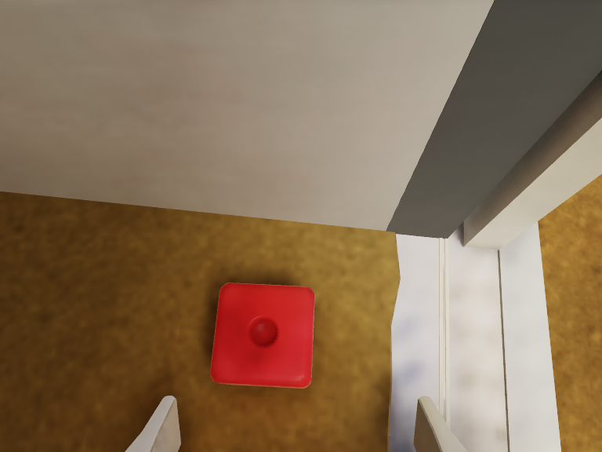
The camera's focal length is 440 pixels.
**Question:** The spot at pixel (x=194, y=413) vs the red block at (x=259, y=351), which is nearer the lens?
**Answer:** the red block at (x=259, y=351)

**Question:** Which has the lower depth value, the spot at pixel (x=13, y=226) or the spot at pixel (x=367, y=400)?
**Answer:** the spot at pixel (x=367, y=400)

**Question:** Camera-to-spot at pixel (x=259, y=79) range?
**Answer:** 0.112 metres

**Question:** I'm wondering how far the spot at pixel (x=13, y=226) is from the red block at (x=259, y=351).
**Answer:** 0.133 metres

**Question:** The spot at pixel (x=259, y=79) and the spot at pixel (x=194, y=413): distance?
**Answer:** 0.128 metres

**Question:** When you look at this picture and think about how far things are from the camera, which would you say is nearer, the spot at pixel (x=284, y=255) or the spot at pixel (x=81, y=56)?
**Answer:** the spot at pixel (x=81, y=56)

